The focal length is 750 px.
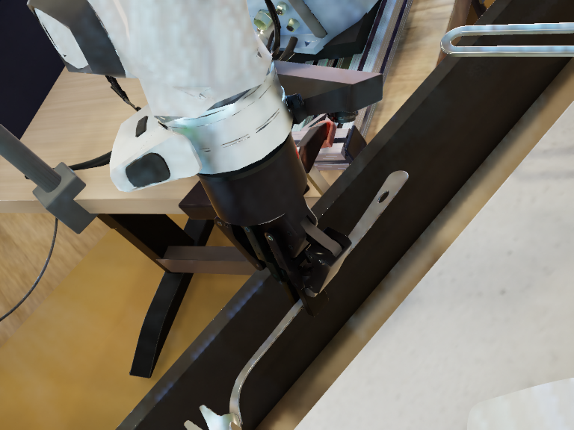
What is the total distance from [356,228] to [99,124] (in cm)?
73.1

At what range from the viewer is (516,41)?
30.32 inches

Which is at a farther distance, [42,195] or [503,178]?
[42,195]

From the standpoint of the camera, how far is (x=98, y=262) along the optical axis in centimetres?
233.4

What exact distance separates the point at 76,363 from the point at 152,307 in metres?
0.320

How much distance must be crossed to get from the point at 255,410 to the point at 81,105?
776 millimetres

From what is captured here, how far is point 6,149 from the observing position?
1103 mm

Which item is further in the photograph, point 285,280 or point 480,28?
point 285,280

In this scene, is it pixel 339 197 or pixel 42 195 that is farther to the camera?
pixel 42 195

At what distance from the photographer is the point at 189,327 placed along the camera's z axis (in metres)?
1.970

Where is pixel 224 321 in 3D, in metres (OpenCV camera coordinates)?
(-0.058, 0.099, 0.692)

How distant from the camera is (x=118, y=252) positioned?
231.0 centimetres

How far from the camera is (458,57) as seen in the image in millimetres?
734

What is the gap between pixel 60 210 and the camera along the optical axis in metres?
1.172

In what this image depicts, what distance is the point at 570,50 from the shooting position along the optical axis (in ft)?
1.545

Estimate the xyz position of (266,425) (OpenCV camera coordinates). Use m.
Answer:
(-0.021, 0.214, 0.762)

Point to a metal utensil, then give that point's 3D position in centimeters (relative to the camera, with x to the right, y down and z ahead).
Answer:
(221, 420), at (-5.3, 16.8, 61.1)

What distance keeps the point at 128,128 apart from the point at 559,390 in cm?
33.5
